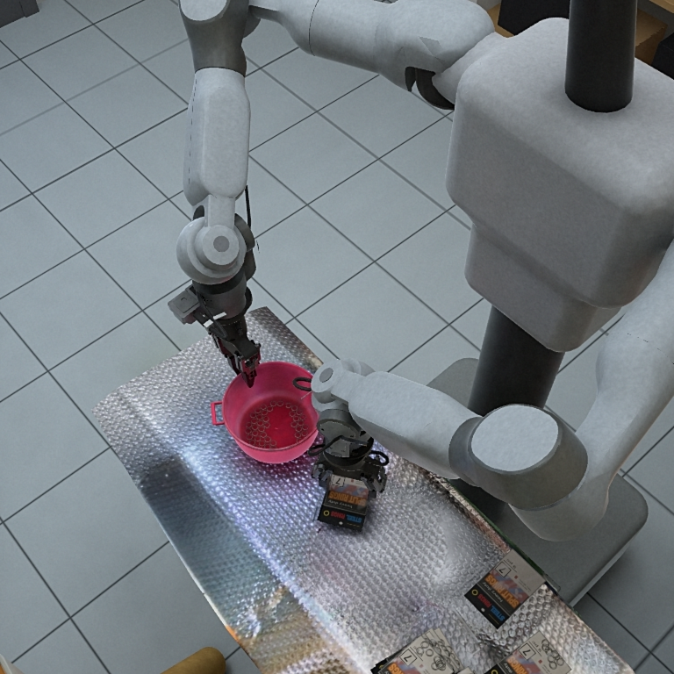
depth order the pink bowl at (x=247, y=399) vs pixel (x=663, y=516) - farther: pixel (x=663, y=516)
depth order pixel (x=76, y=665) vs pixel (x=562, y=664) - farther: pixel (x=76, y=665)
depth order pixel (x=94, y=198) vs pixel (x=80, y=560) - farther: pixel (x=94, y=198)
